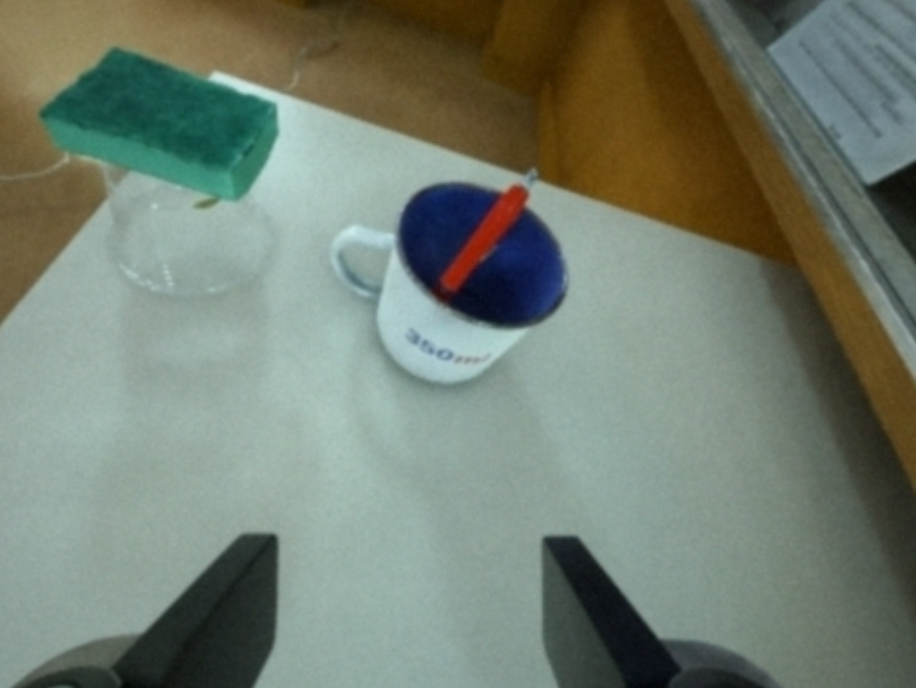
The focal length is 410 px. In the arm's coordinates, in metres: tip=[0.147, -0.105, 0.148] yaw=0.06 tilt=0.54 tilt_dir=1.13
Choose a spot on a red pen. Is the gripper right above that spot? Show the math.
Red pen: pixel (506, 213)
Where the gripper would land: (341, 576)
Error right in the picture ≈ 0.063 m
Error up in the picture ≈ 0.175 m
Picture right, in the arm's axes = (cos(yaw), sin(yaw)) = (cos(0.06), sin(0.06)) = (0.998, 0.060)
Picture up, in the arm's axes = (-sin(yaw), cos(yaw)) = (-0.060, 0.998)
Move = error right * picture right + error up * picture up = 0.063 * (0.998, 0.060) + 0.175 * (-0.060, 0.998) = (0.052, 0.178) m
Goal = tip + move = (0.147, -0.105) + (0.052, 0.178) = (0.199, 0.073) m
Length of the move = sqrt(0.052^2 + 0.178^2) = 0.185 m
Lined up (within 0.02 m)? 0.185 >= 0.02, so no
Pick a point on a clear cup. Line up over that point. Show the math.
Clear cup: pixel (195, 236)
Where the gripper would land: (341, 576)
Error right in the picture ≈ -0.102 m
Error up in the picture ≈ 0.157 m
Picture right, in the arm's axes = (cos(yaw), sin(yaw)) = (cos(0.06), sin(0.06)) = (0.998, 0.060)
Picture up, in the arm's axes = (-sin(yaw), cos(yaw)) = (-0.060, 0.998)
Move = error right * picture right + error up * picture up = -0.102 * (0.998, 0.060) + 0.157 * (-0.060, 0.998) = (-0.111, 0.151) m
Goal = tip + move = (0.147, -0.105) + (-0.111, 0.151) = (0.036, 0.046) m
Length of the move = sqrt((-0.111)^2 + 0.151^2) = 0.187 m
Lined up before moving (within 0.02 m)? 0.187 >= 0.02, so no
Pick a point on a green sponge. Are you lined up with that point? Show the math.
Green sponge: pixel (114, 103)
Where the gripper would land: (341, 576)
Error right in the picture ≈ -0.131 m
Error up in the picture ≈ 0.180 m
Picture right, in the arm's axes = (cos(yaw), sin(yaw)) = (cos(0.06), sin(0.06)) = (0.998, 0.060)
Picture up, in the arm's axes = (-sin(yaw), cos(yaw)) = (-0.060, 0.998)
Move = error right * picture right + error up * picture up = -0.131 * (0.998, 0.060) + 0.180 * (-0.060, 0.998) = (-0.142, 0.172) m
Goal = tip + move = (0.147, -0.105) + (-0.142, 0.172) = (0.005, 0.067) m
Length of the move = sqrt((-0.142)^2 + 0.172^2) = 0.223 m
Lined up (within 0.02 m)? 0.223 >= 0.02, so no
